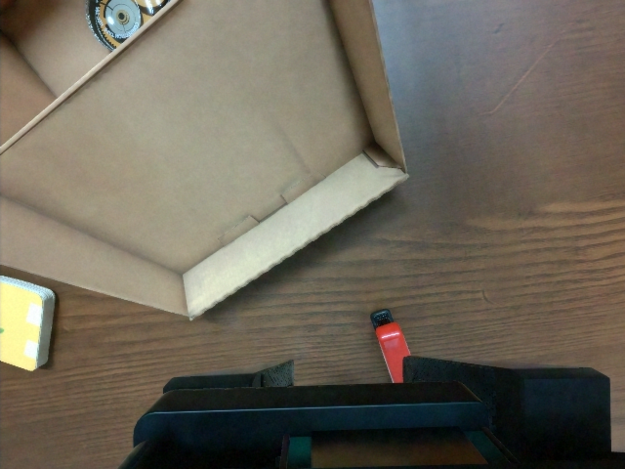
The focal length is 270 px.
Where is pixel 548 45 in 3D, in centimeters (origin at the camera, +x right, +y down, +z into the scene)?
(17.4, -13.9, 20.1)

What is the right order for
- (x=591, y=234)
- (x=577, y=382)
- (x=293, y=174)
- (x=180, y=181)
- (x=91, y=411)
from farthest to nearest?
(x=91, y=411) → (x=591, y=234) → (x=293, y=174) → (x=180, y=181) → (x=577, y=382)

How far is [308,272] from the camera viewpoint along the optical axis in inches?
9.53

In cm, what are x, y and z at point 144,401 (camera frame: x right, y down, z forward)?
(-16.9, 16.7, 27.4)

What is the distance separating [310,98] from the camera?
164 millimetres

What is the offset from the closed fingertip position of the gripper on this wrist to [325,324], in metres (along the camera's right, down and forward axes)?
(-0.006, 0.016, 0.117)

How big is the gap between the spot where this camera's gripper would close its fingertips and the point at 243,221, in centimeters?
13.0

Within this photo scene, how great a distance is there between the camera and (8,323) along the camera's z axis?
244mm

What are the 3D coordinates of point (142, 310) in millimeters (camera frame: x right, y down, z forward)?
(-157, 70, 252)

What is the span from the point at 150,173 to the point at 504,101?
0.256 m

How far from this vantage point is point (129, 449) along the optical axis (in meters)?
0.288

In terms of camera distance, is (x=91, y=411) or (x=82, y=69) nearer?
(x=82, y=69)

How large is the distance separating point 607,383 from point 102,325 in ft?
1.090

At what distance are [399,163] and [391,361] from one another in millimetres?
152

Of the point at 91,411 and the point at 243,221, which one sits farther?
the point at 91,411

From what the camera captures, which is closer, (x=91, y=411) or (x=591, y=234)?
(x=591, y=234)

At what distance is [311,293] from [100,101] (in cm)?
19.3

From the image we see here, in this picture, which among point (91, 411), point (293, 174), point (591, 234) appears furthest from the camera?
point (91, 411)

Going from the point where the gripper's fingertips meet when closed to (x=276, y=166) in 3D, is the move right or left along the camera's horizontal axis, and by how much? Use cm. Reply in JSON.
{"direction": "left", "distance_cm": 4.3}

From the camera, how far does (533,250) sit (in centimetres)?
23.5

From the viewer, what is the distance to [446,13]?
19.7 centimetres

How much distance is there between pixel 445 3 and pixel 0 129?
0.971 ft

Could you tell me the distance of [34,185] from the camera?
14.3cm

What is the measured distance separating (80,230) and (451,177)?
26.6cm

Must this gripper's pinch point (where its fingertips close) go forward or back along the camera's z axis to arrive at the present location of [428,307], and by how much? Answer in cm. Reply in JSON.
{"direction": "forward", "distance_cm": 11.1}

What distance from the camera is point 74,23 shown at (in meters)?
0.201

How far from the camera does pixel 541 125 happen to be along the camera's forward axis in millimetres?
213
